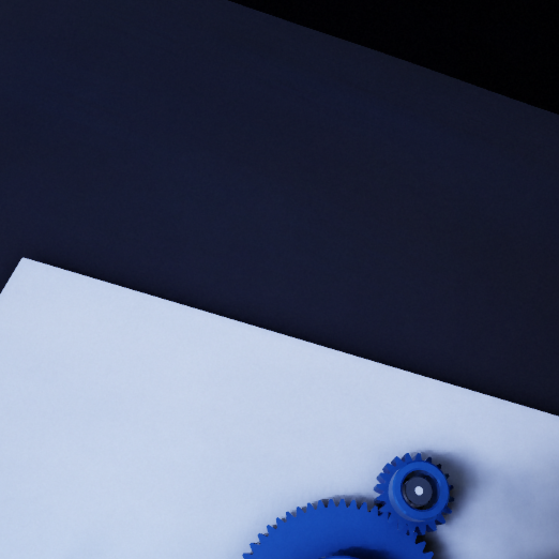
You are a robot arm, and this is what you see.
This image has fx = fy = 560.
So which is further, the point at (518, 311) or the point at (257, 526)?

the point at (518, 311)

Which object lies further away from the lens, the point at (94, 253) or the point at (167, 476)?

the point at (94, 253)

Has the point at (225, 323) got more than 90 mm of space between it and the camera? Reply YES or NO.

YES

